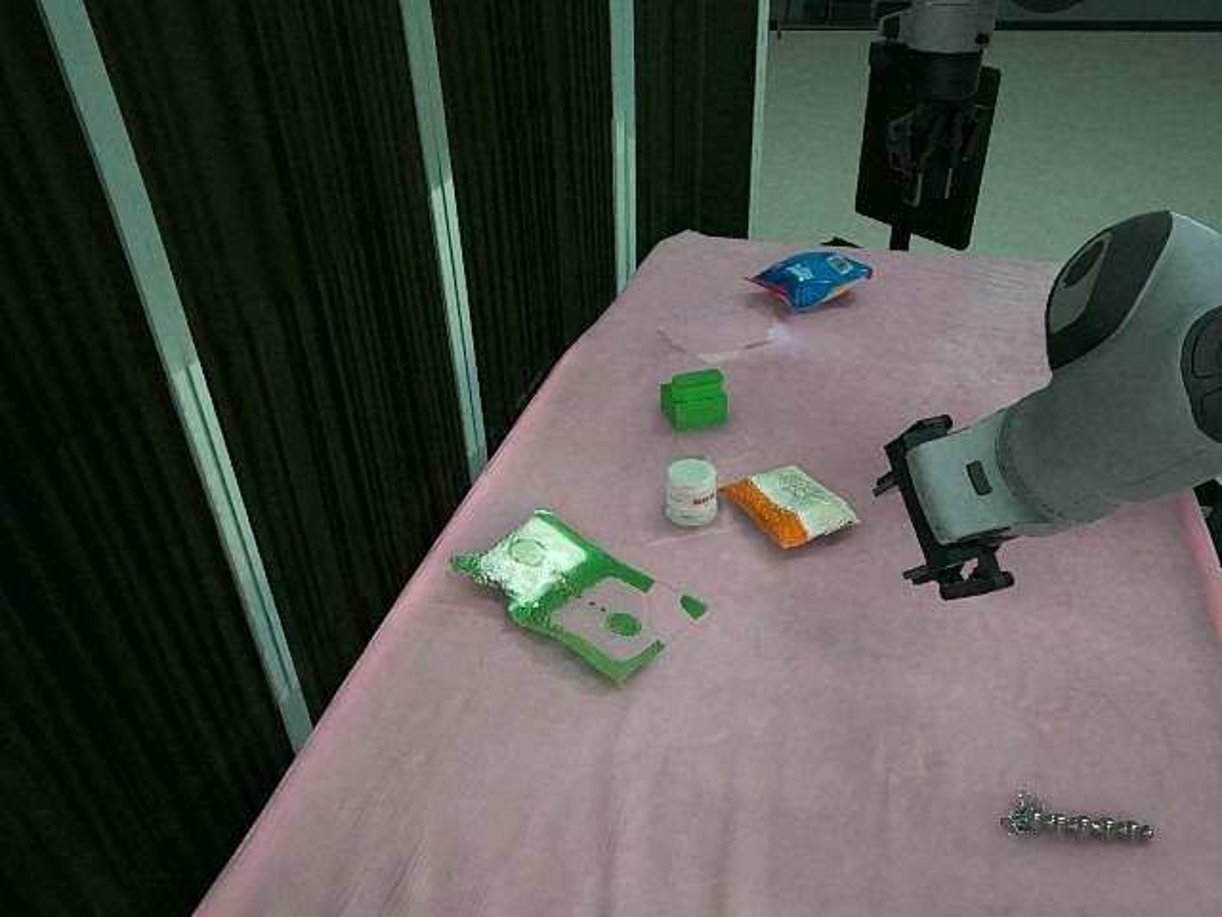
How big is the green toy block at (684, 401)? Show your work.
Physical size ~ 8.3 cm
Edges: (660, 406), (727, 394)
Apparent size = sqrt((727 - 660)**2 + (406 - 394)**2) = 68 px
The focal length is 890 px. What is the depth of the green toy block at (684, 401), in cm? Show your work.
Distance from the camera = focal length * physical size / apparent size = 890 * 8.3 / 68 = 108.6 cm
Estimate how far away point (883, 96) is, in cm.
202.0
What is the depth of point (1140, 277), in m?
0.49
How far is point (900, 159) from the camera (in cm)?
102.3
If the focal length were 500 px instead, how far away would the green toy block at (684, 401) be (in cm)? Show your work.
Distance from the camera = focal length * physical size / apparent size = 500 * 8.3 / 68 = 61.0 cm
